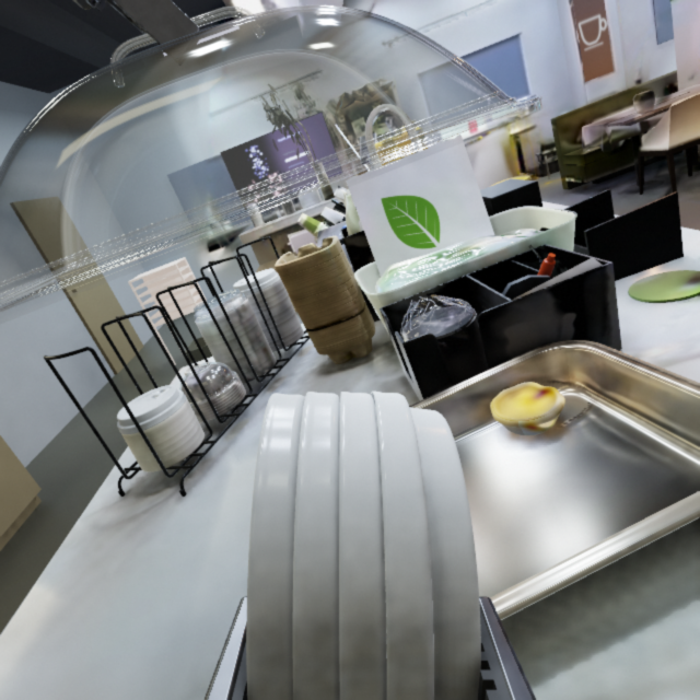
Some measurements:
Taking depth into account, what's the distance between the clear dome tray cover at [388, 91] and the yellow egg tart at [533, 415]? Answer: Approximately 322 mm.
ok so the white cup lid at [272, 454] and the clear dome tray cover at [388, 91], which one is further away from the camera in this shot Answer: Farther: the clear dome tray cover
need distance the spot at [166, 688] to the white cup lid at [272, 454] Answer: approx 364 mm
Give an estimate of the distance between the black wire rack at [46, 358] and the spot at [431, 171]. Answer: Looks like 626 mm.
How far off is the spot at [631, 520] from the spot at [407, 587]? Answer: The distance is about 330 mm.
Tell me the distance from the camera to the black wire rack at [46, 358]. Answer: Depth: 549 mm.
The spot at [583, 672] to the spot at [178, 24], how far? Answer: It's about 458 mm.
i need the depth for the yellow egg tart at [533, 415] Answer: The depth is 453 mm.
